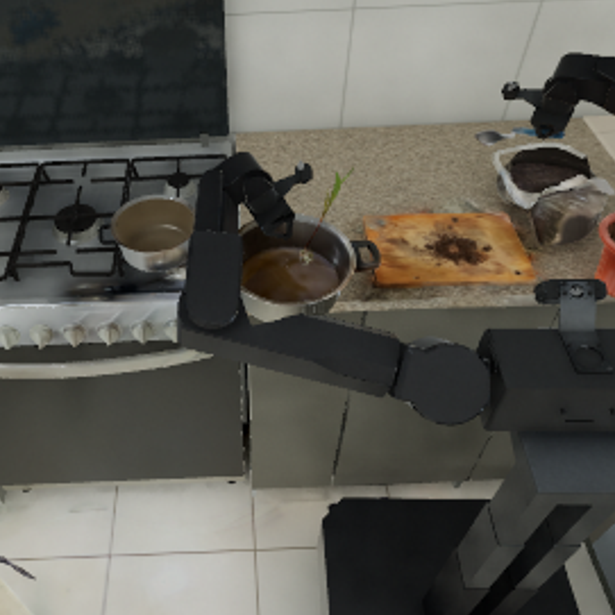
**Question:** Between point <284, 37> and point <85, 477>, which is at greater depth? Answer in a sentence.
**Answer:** My answer is point <85, 477>.

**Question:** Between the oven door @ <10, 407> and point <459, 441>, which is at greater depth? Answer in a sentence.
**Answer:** My answer is point <459, 441>.

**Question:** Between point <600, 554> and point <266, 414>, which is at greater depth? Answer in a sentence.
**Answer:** My answer is point <600, 554>.

